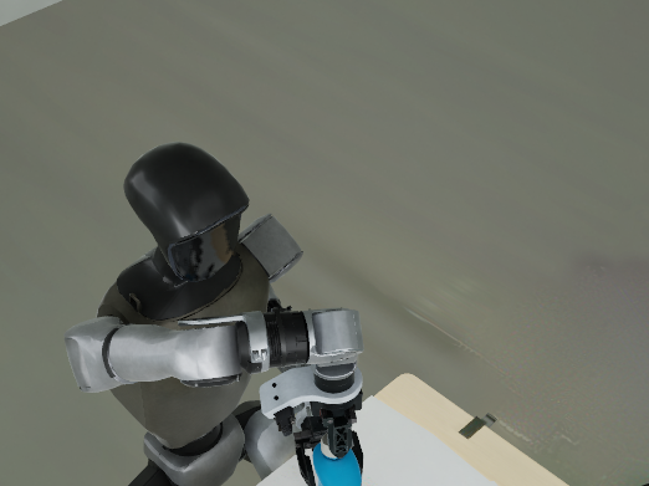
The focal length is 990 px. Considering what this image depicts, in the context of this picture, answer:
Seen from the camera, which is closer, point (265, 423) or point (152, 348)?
point (152, 348)

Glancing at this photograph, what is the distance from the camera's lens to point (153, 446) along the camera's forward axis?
1.470 meters

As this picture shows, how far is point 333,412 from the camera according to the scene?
1161 mm

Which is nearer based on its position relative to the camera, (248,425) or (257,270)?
(257,270)

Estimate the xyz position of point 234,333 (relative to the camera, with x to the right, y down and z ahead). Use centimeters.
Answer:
(-9.4, 9.5, 103.7)

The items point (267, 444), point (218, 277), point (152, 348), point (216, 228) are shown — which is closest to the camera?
point (152, 348)

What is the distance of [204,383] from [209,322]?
63 millimetres

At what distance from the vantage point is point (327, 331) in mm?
1046

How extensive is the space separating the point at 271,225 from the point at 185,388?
0.239 metres

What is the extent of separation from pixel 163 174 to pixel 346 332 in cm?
26.0

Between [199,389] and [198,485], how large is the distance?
26.3 centimetres

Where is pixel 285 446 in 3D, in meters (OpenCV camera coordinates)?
(-0.062, 0.320, 1.545)

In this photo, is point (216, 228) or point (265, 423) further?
point (265, 423)

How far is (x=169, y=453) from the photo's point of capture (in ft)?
4.793

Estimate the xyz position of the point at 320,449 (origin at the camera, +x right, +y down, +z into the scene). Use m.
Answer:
(-0.006, 0.265, 1.265)

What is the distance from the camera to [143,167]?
3.584 ft

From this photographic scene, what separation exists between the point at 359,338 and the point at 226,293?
0.775 ft

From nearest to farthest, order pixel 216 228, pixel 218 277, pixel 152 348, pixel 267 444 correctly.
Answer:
pixel 152 348 < pixel 216 228 < pixel 218 277 < pixel 267 444

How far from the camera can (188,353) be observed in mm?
1011

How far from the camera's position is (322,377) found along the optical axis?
1.122 metres

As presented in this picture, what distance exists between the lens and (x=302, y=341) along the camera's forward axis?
3.394ft

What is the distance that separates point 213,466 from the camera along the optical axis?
147.1cm

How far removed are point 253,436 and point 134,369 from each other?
0.510 m
